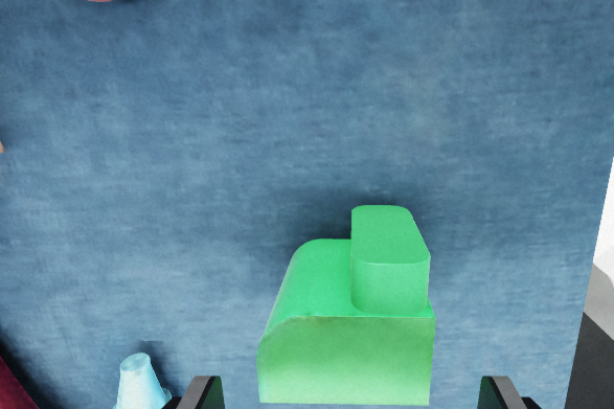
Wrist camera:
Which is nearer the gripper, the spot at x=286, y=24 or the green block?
the green block

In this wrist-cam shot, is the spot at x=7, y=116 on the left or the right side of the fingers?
left

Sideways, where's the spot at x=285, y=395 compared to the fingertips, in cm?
2.4 centimetres to the left

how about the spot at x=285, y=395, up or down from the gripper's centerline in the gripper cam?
down

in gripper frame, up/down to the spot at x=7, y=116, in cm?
8.1 centimetres up

